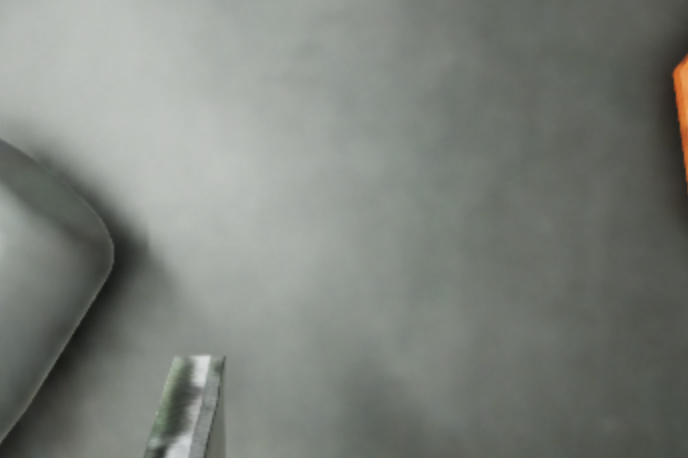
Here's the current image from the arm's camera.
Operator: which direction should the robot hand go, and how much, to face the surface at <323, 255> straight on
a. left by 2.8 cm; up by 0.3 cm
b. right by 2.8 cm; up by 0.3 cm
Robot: a
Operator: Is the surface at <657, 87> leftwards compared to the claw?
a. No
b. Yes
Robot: a
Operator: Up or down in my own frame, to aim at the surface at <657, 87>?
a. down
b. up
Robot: b
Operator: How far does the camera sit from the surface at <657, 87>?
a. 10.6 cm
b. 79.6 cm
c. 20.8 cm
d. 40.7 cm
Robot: c
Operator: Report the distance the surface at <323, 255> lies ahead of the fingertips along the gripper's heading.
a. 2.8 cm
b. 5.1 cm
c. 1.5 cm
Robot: b
